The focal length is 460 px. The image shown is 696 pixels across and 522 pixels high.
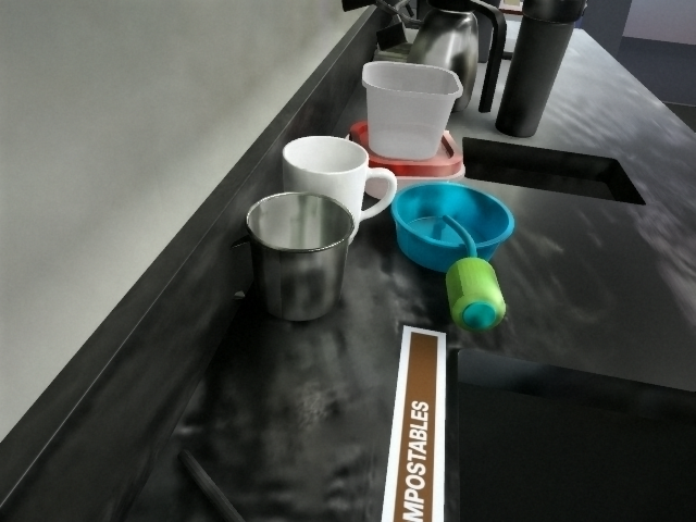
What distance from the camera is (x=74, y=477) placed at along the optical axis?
0.196 metres

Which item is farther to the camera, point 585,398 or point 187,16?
point 585,398

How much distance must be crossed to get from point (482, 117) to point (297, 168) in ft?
1.657

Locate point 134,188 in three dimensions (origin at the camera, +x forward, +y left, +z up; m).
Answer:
(0.232, 0.107, 0.036)

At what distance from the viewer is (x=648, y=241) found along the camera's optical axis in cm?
51.9

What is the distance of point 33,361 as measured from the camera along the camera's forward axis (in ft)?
0.601

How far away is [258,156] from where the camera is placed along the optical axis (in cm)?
37.8

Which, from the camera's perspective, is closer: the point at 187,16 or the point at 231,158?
the point at 187,16

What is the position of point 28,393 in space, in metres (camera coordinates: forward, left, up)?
(0.184, 0.126, -0.052)

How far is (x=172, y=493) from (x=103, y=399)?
0.302ft

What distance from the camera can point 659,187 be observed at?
0.631 meters

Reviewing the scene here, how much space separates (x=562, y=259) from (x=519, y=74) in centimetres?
33.9

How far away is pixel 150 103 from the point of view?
23.4cm

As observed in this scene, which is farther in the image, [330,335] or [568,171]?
[568,171]

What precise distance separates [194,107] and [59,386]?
171 millimetres

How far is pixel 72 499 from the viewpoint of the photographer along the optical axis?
0.647 ft

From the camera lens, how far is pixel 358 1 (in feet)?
1.778
